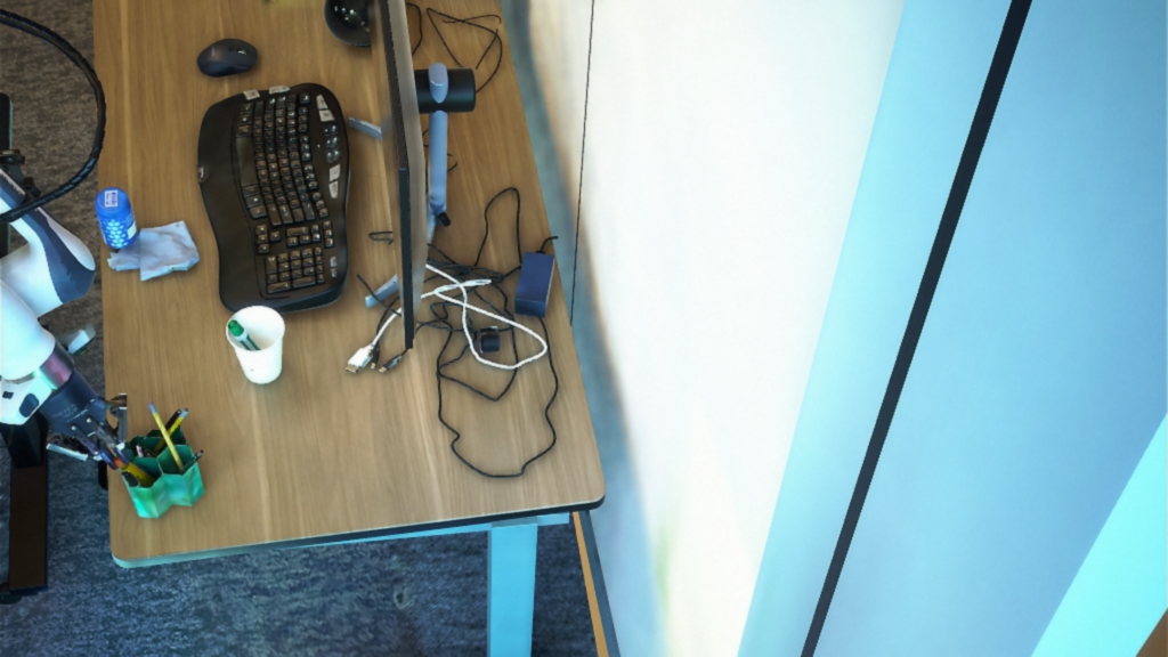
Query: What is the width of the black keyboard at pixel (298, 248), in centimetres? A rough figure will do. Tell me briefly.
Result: Maybe 24 centimeters.
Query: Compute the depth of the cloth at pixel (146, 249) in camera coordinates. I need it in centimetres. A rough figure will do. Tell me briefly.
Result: Somewhere near 297 centimeters.
